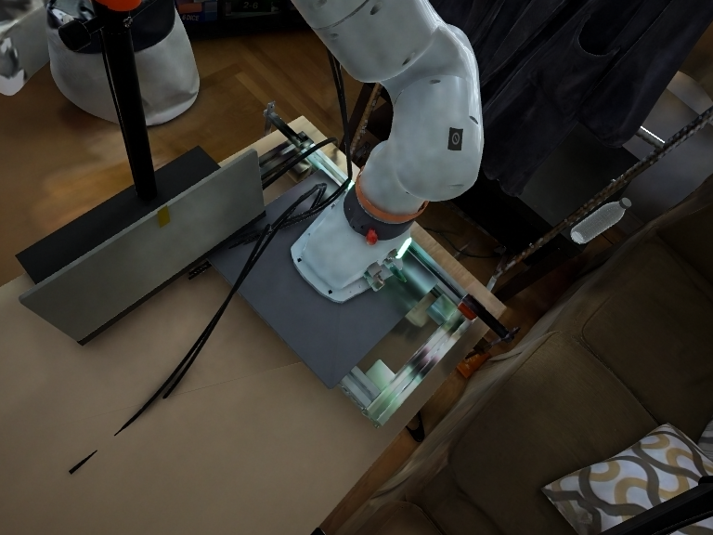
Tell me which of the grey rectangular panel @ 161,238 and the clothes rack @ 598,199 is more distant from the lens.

The clothes rack.

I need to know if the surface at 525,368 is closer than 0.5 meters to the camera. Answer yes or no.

No.

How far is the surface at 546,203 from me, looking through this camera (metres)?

About 1.51 meters.

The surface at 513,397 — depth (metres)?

About 1.18 meters.

